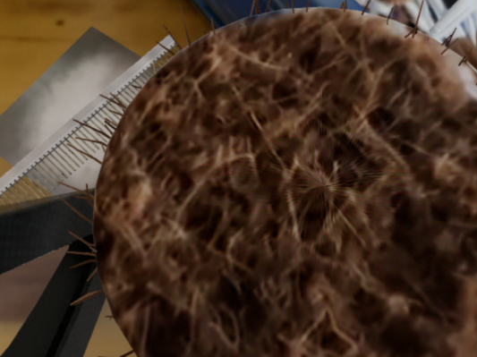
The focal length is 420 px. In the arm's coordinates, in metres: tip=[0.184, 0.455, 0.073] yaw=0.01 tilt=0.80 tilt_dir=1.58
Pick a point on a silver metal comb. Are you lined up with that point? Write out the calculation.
Silver metal comb: at (82, 113)
Going straight down, the gripper lands at: (303, 238)
Offset right in the picture ~ -0.131 m
Offset up in the picture ~ 0.099 m
Picture right, in the arm's axes = (cos(yaw), sin(yaw)) = (cos(0.01), sin(0.01)) = (1.000, 0.010)
Picture up, in the arm's axes = (-sin(yaw), cos(yaw)) = (-0.010, 1.000)
Move = offset right * picture right + offset up * picture up = -0.131 * (1.000, 0.010) + 0.099 * (-0.010, 1.000) = (-0.132, 0.098) m
Goal = tip + move = (0.184, 0.455) + (-0.132, 0.098) = (0.052, 0.553) m
Length of the move = sqrt((-0.132)**2 + 0.098**2) = 0.164 m
Lined up (within 0.02 m)? 0.164 >= 0.02, so no
